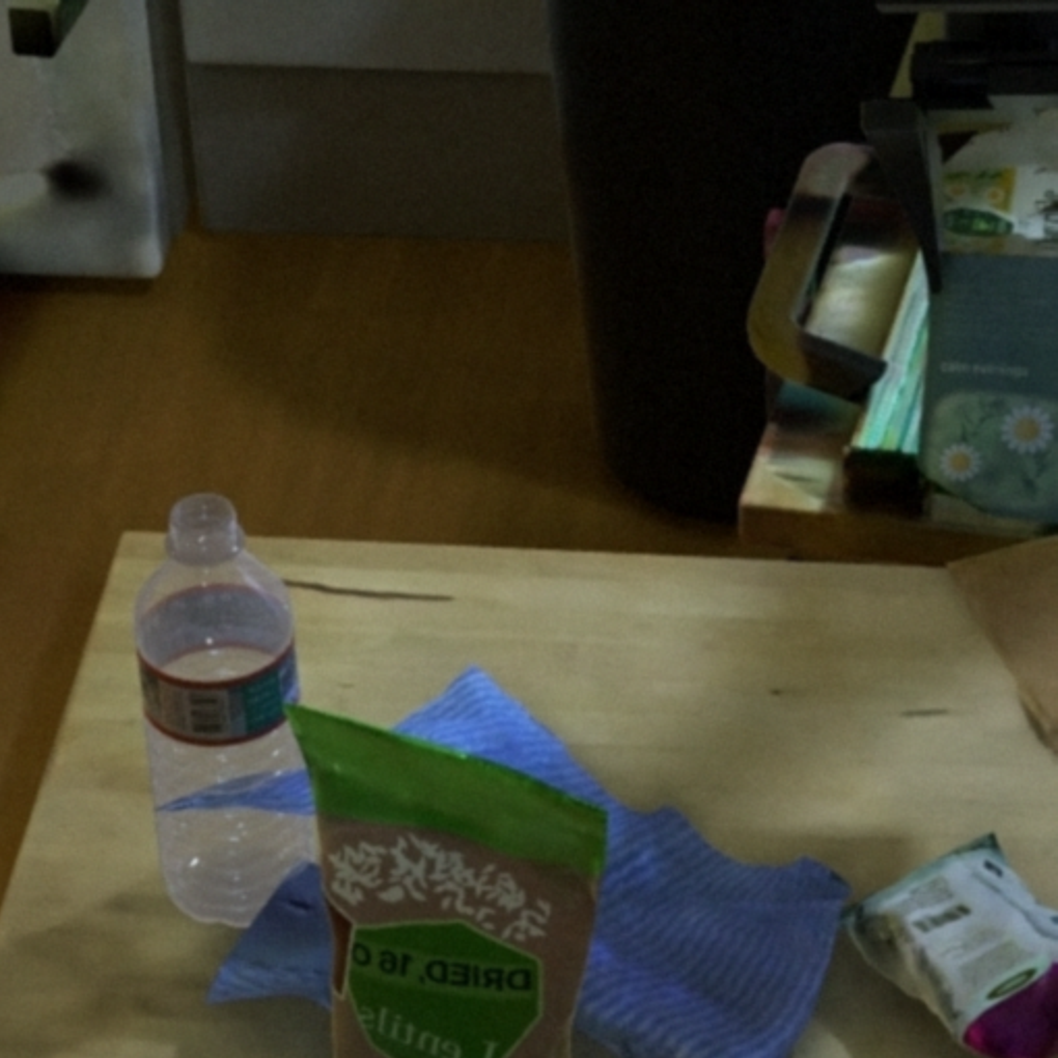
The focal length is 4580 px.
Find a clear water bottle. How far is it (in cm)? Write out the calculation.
Location: (216, 679)
Edge pixels: (198, 493), (233, 794)
Size in the image = sqrt((233 - 198)**2 + (794 - 493)**2) = 303 px
Actual size ~ 12.5 cm
Distance = focal length * actual size / size in the image = 4580 * 12.5 / 303 = 188.9 cm
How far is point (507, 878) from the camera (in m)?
1.672
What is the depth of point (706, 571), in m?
2.076
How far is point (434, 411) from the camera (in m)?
3.695
